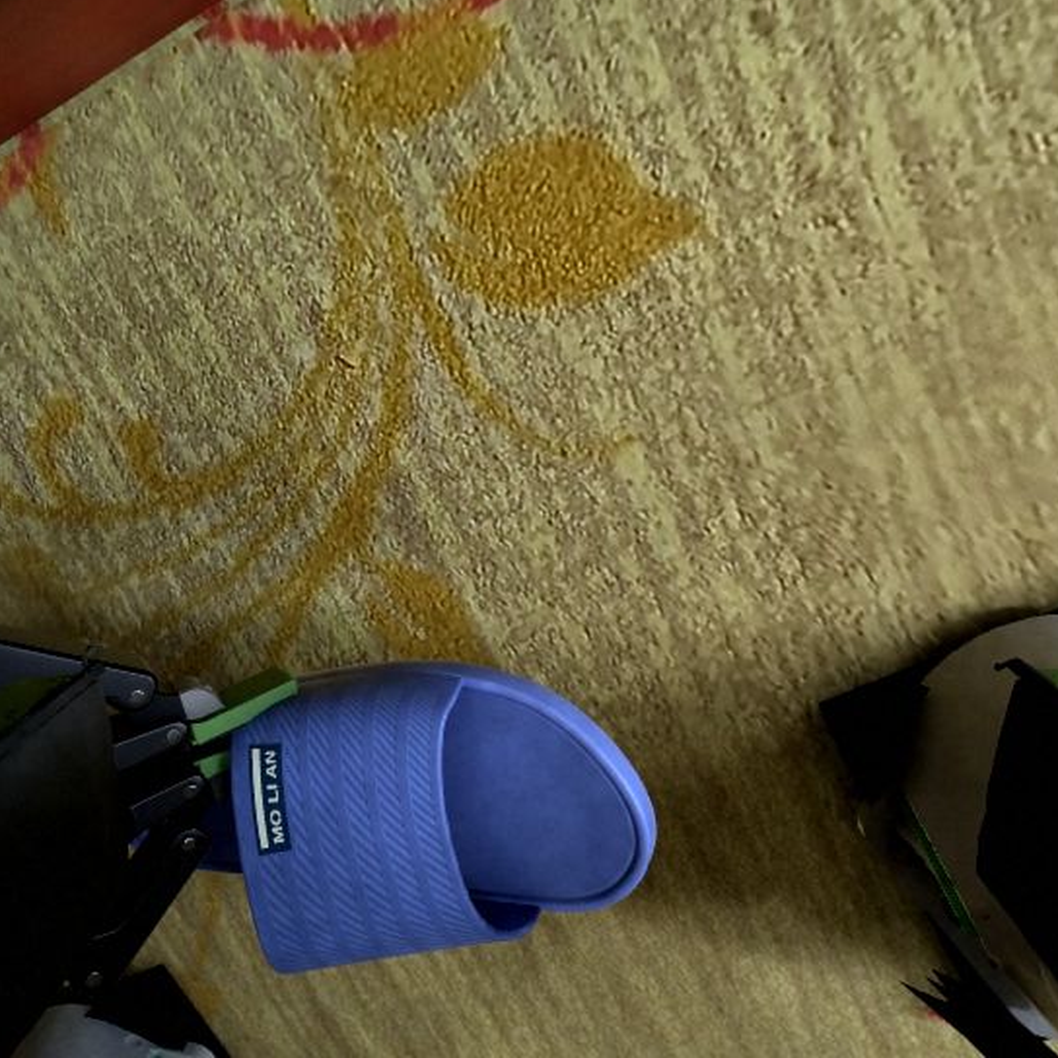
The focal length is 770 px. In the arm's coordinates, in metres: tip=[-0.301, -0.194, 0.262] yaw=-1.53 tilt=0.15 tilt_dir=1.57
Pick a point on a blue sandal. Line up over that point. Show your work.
Blue sandal: pixel (372, 829)
Spot straight below the gripper: (619, 392)
Gap right in the picture ≈ -0.074 m
Gap up in the picture ≈ -0.128 m
Picture right, in the arm's axes = (cos(yaw), sin(yaw)) = (cos(-1.53), sin(-1.53)) = (0.041, -0.999)
Picture up, in the arm's axes = (-sin(yaw), cos(yaw)) = (0.999, 0.041)
Move = gap right * picture right + gap up * picture up = -0.074 * (0.041, -0.999) + (-0.128) * (0.999, 0.041) = (-0.131, 0.069) m
New position = tip + move = (-0.301, -0.194) + (-0.131, 0.069) = (-0.432, -0.125) m
Distance to move = sqrt((-0.131)^2 + 0.069^2) = 0.148 m
Lined up before the move (within 0.02 m)? 0.148 >= 0.02, so no
